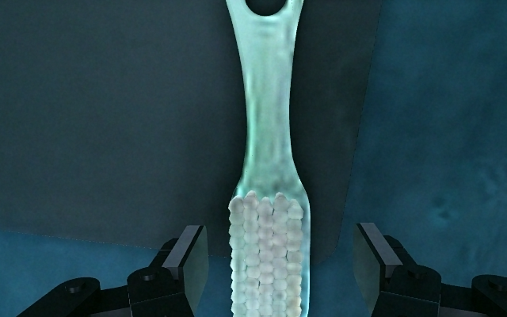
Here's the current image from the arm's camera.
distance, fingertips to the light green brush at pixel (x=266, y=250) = 10 mm.
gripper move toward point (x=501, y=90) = 93 mm right, then 60 mm up, then 33 mm forward.
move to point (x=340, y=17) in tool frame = 24 mm right, then 89 mm up, then 29 mm forward.
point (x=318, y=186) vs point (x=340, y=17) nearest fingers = Point (x=318, y=186).
